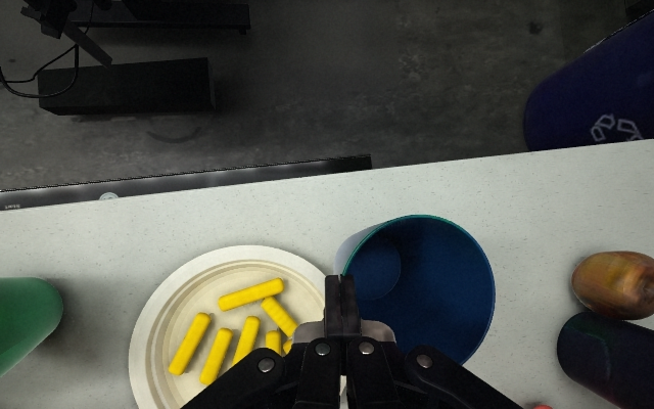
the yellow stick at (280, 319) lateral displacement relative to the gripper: 4.5 cm left.
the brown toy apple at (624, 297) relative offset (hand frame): 24.9 cm right, 8.5 cm down, 9.7 cm forward.
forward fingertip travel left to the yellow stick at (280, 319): 8.3 cm.
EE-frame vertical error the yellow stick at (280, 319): 9.7 cm down.
